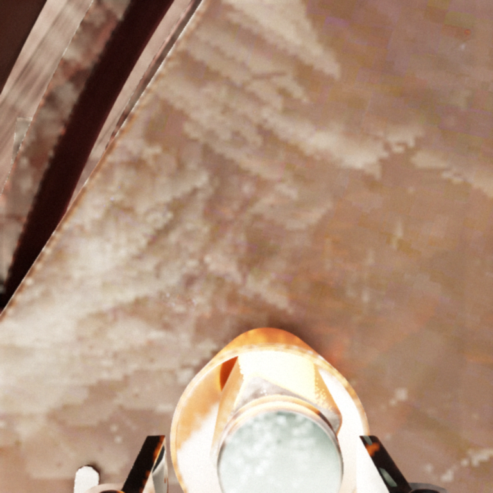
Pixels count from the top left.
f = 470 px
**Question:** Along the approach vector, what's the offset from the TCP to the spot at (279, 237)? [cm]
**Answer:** Still 9.6 cm.

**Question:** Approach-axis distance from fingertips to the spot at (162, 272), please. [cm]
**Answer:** Estimated 9.8 cm.

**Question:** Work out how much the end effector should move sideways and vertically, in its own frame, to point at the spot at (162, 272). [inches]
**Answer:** Move 2.1 in to the left and 2.2 in up.

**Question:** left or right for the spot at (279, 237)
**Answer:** Looks like right.

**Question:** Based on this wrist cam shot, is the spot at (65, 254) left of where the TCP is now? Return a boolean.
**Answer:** True

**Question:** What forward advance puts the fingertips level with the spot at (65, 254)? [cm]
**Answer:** It's 10.0 cm.

